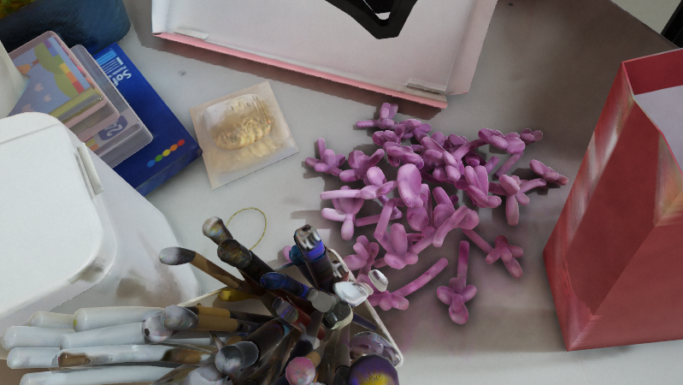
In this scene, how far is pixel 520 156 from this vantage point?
0.47 metres

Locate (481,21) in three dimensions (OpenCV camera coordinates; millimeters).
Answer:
(126, -153, 466)

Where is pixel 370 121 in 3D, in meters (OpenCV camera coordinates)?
(0.027, -0.067, 0.493)

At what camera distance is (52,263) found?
28.7 centimetres

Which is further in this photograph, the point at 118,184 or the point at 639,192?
the point at 118,184

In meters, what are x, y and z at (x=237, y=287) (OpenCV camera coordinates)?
(-0.064, 0.057, 0.337)

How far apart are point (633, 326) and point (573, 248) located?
68 mm

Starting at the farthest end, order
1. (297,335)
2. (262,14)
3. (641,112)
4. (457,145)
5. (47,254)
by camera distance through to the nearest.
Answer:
(262,14) → (457,145) → (297,335) → (47,254) → (641,112)

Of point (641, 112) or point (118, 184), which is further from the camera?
point (118, 184)

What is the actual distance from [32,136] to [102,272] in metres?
0.10

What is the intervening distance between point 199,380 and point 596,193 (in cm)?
23.2

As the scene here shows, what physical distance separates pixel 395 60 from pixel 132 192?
262 mm

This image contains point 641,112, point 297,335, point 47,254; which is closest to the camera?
point 641,112

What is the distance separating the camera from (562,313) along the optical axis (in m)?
0.40

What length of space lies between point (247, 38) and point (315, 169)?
0.17m

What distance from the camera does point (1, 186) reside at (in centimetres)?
30.6

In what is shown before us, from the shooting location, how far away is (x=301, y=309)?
14.96 inches

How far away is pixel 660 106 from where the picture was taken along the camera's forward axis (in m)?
0.28

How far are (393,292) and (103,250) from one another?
0.700 feet

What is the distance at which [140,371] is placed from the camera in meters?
0.29

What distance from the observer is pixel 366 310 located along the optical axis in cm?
43.0

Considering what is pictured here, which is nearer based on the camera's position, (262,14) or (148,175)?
(148,175)

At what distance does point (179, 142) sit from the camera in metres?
0.49
